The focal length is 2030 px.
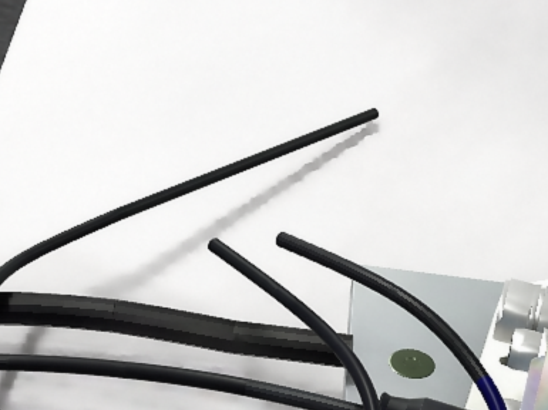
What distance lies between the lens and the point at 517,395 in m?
0.743

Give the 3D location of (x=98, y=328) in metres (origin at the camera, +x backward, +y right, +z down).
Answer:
(-0.780, -0.067, 0.047)

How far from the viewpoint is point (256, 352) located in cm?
77.5

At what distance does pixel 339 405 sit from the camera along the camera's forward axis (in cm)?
70.9

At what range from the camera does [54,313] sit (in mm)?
777

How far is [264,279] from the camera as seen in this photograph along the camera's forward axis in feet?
2.459

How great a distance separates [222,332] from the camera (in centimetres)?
77.5

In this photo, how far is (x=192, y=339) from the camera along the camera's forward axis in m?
0.777

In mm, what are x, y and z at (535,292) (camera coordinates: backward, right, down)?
(-711, 91, 30)

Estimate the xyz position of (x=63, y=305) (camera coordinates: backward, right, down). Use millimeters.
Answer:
(-777, -81, 39)

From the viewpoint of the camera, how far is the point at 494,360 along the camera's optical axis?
2.491 ft

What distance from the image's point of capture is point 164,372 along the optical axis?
2.406 feet
